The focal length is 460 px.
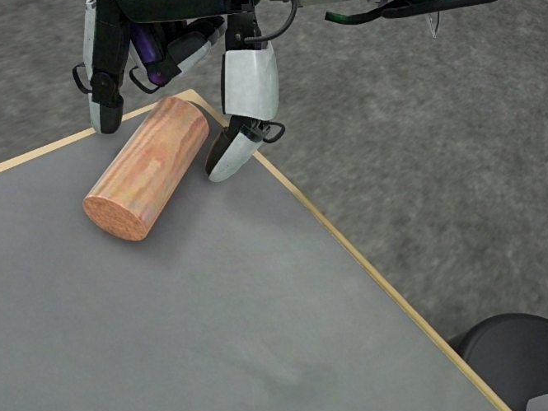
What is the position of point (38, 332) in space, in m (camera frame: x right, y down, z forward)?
(-0.141, 0.076, 0.276)

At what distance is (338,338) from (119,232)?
0.166 m

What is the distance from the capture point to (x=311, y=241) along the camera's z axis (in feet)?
1.153

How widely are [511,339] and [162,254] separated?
92.5 cm

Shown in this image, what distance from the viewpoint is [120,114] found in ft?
1.090

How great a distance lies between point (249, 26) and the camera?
0.909 ft

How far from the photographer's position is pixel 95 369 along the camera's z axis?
0.889 ft

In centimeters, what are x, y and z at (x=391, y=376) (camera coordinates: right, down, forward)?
(7.9, 11.5, 30.6)

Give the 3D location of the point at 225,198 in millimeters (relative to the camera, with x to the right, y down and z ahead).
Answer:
(-38, -6, 357)

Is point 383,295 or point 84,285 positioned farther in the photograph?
point 383,295

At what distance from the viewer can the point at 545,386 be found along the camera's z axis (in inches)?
37.00

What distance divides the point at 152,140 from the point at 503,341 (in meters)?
0.940

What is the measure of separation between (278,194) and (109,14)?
0.173 m

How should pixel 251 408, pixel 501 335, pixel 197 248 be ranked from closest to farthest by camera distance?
pixel 251 408 < pixel 197 248 < pixel 501 335

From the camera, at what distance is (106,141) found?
362 mm

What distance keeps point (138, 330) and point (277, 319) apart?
0.091 meters

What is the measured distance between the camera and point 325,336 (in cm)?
31.2

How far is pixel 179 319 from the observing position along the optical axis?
0.297 metres

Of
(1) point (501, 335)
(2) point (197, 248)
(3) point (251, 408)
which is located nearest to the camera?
(3) point (251, 408)

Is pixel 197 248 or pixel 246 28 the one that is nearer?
pixel 246 28

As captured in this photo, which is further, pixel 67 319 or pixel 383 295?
pixel 383 295

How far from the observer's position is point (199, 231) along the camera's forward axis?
0.336 meters

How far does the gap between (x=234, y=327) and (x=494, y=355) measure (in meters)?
0.847
